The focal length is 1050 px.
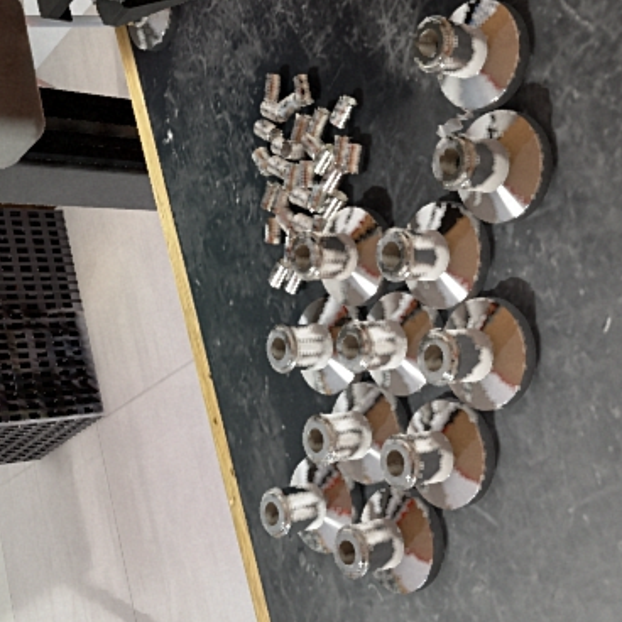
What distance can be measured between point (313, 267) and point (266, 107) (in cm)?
13.3

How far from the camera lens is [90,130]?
1218 millimetres

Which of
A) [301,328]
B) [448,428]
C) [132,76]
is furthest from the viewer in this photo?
[132,76]

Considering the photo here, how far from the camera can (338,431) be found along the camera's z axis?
0.561 m

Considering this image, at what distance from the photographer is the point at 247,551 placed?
27.20 inches

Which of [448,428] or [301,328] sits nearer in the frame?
[448,428]

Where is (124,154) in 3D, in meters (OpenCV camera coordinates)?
(-0.213, -0.180, 1.230)

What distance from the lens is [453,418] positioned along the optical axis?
53.3 centimetres

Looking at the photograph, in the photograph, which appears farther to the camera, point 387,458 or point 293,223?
point 293,223

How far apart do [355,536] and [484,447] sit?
82mm

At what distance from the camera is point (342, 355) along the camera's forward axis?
54.9 centimetres

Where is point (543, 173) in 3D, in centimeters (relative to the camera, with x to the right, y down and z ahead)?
(11.1, -6.6, 49.1)

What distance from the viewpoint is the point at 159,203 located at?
764 millimetres

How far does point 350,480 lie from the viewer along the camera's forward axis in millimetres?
603

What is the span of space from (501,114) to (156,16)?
323mm

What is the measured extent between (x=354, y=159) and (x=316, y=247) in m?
0.060

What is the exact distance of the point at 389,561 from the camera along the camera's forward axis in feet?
1.816

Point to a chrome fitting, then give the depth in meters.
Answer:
(494,54), 0.504 meters
